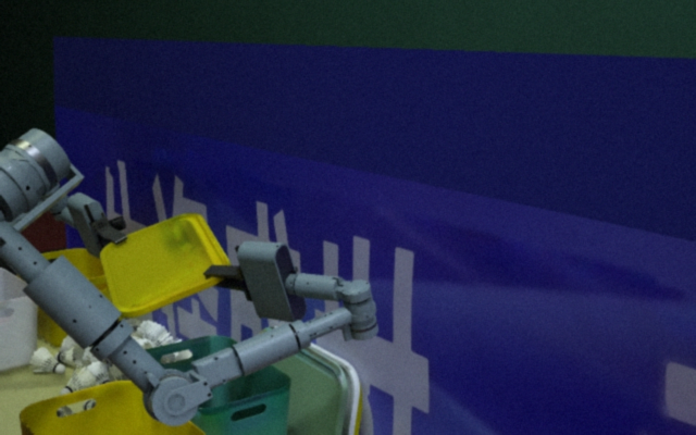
Which is farther away in this picture, the white shuttlecock at (37,362) or the yellow lid at (139,274)? -> The white shuttlecock
Ranking the spot at (509,256) and the spot at (400,287) by distance from the camera, which comes out farther? -> The spot at (400,287)
If I drew a straight line from the yellow lid at (139,274) to the white shuttlecock at (37,362), how long would it be, in metres? -> 0.63 metres
depth of the spot at (195,280)
I need it in metres. -> 1.46 metres
